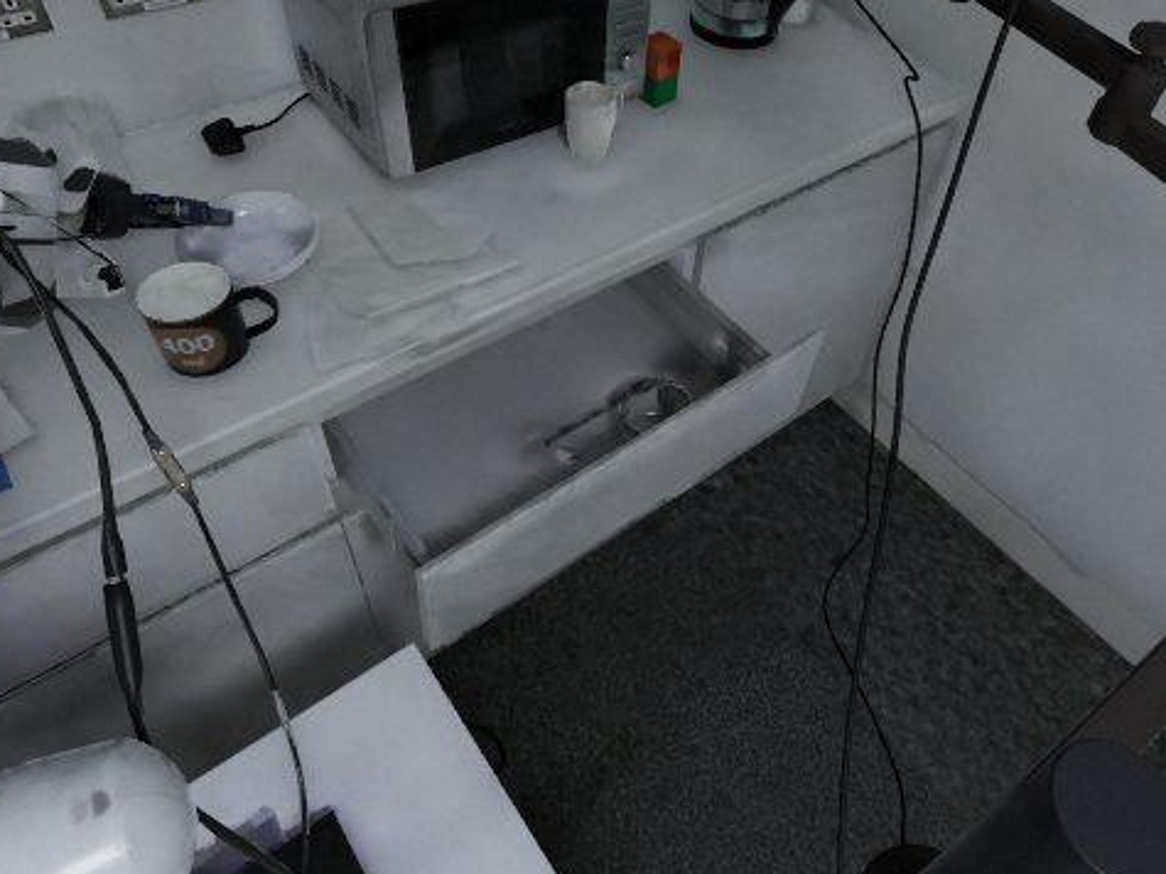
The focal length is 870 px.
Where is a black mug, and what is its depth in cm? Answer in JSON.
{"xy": [192, 342], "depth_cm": 89.8}
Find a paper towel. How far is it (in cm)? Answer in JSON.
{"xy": [344, 342], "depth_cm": 98.9}
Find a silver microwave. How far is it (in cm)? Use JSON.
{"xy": [374, 38], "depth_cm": 103.3}
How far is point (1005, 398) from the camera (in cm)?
176.3
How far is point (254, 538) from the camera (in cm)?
103.3
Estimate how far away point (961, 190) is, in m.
1.634
